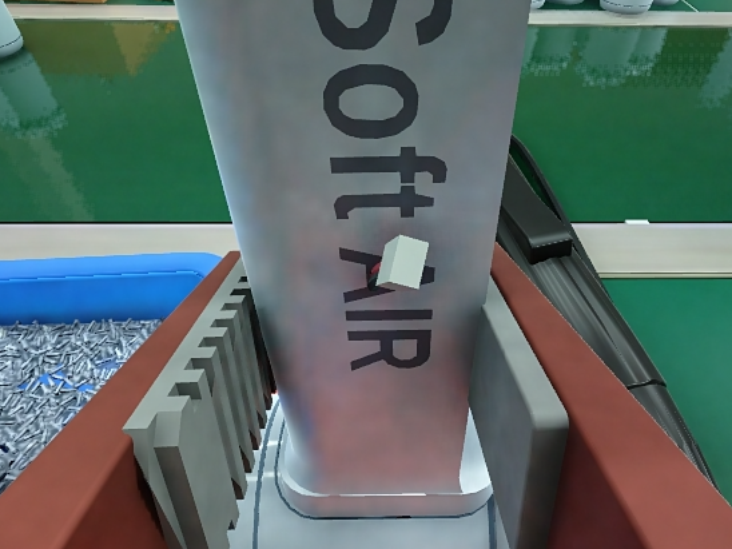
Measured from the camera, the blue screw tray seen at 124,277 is 20 cm away.
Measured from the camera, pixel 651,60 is 42 cm away.
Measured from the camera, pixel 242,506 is 9 cm away.
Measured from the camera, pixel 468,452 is 9 cm away.
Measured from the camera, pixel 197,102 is 36 cm away.
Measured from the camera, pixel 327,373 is 6 cm away.
